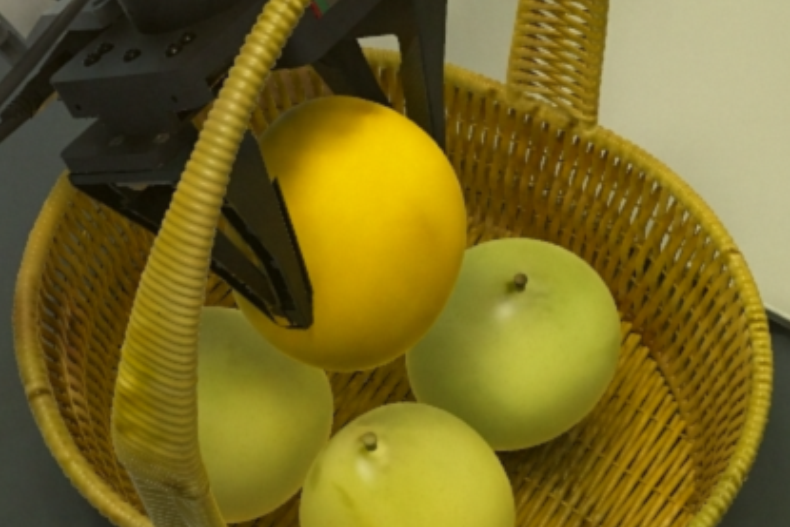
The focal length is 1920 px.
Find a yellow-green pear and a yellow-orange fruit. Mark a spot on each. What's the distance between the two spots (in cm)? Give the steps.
Yellow-green pear: at (429, 474), depth ≈ 63.4 cm
Yellow-orange fruit: at (377, 253), depth ≈ 59.2 cm
Difference in the image plane ≈ 7.2 cm
Depth difference = 63.4 − 59.2 = 4.2 cm
Straight-line distance = √(difference in the image plane² + depth difference²) = √(7.2² + 4.2²) = 8.3 cm
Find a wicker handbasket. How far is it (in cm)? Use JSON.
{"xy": [147, 411], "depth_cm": 50.8}
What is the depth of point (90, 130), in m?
0.585
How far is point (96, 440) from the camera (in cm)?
69.4
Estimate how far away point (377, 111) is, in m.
0.606
